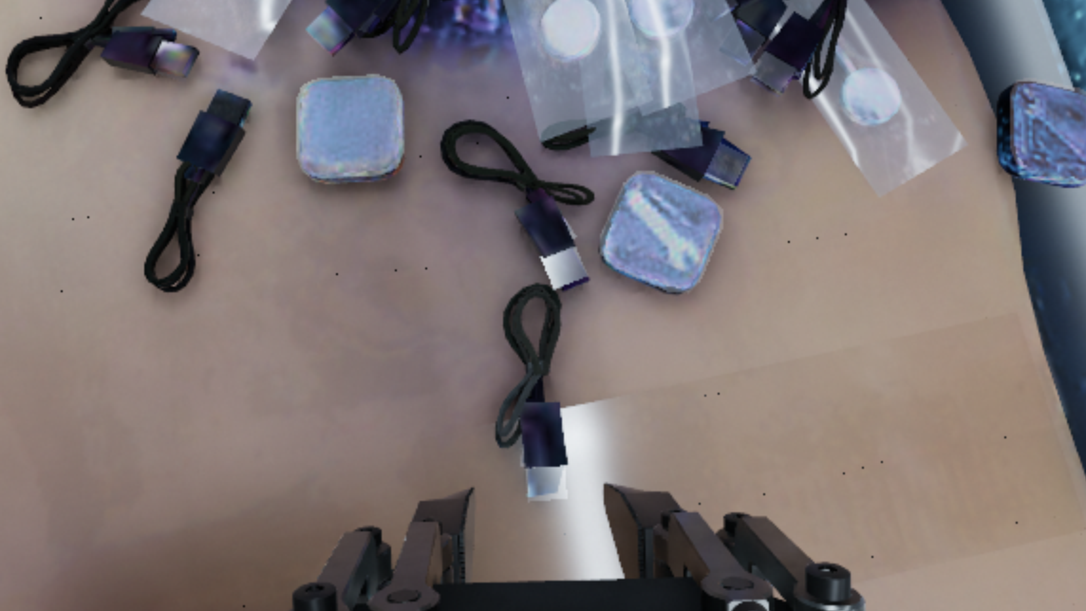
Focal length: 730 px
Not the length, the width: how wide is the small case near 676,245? I'd put it at 40 millimetres.
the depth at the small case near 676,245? It's roughly 268 millimetres from the lens.
